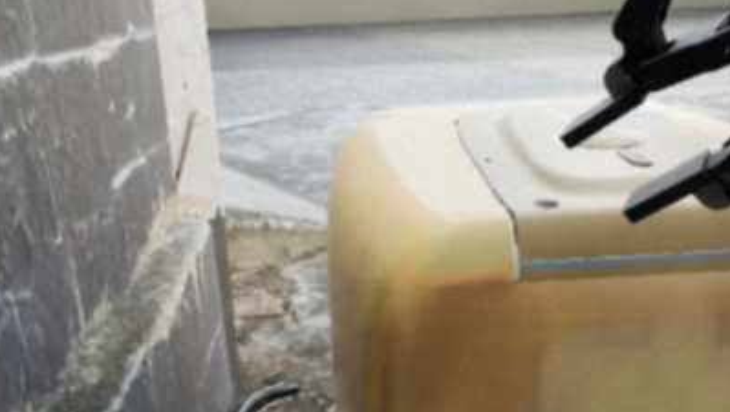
What's the camera's distance to the spot at 504,242 in mm? Estimated at 410 mm.
hey which is further back, the spot at 169,352 or the spot at 33,390 The spot at 169,352 is deeper.
What's the additional depth of the spot at 59,216 compared with the spot at 540,390 in mm? Around 74 mm deeper.
If you measured from the camera, would the spot at 240,237 or the spot at 374,303 be closer? It looks like the spot at 374,303 is nearer.
I'd like to know the distance between the spot at 59,216 and the spot at 504,242. Report lengths in mm. Looks like 289 mm.
